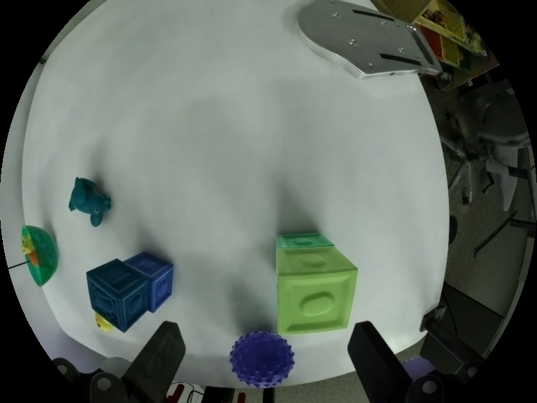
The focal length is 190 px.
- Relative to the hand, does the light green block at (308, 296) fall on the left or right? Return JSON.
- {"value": "right"}
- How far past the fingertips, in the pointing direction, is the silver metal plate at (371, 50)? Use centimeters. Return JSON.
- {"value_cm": 12.7}
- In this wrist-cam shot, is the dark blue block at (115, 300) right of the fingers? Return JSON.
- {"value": false}
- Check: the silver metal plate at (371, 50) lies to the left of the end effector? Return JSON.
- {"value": false}
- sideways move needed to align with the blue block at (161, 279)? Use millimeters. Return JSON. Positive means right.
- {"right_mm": -134}
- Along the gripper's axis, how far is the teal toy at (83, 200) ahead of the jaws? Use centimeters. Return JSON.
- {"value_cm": 10.4}
